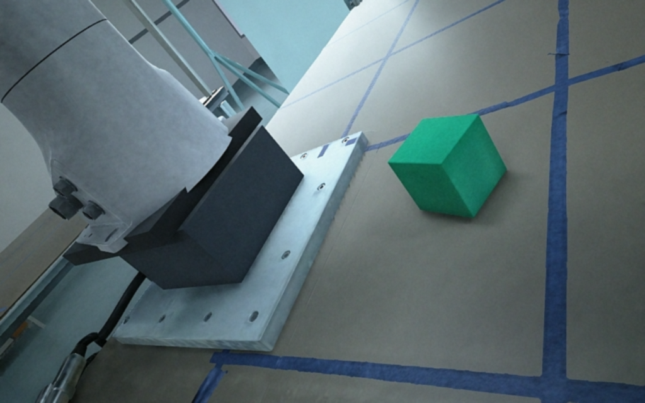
**Looking at this photo, what's the depth of the green cube seen at x=465, y=153?
1) 12.5 cm
2) 27.0 cm**
2

**Is the camera more than 300 cm away from the point at x=12, y=265?
1) Yes
2) No**
2

**Could you tell me how far apart the green cube seen at x=465, y=153 and the point at x=543, y=296 really are?
1) 18.7 cm
2) 9.9 cm**
2

**Give the depth of the point at x=543, y=296 relative to the camera.
1) 6.4 cm
2) 11.7 cm
3) 21.3 cm**
3

**How far is the point at x=600, y=0 from where the picture was taken?
1) 405.3 cm
2) 84.2 cm
3) 184.7 cm
4) 38.3 cm**
4

**Would you say the point at x=240, y=133 or the point at x=53, y=271 is farther from the camera?
1) the point at x=53, y=271
2) the point at x=240, y=133**
1

**Any idea how far the point at x=12, y=265 is from the point at x=270, y=276?
1) 70.3 cm
2) 143.3 cm
3) 34.5 cm**
2

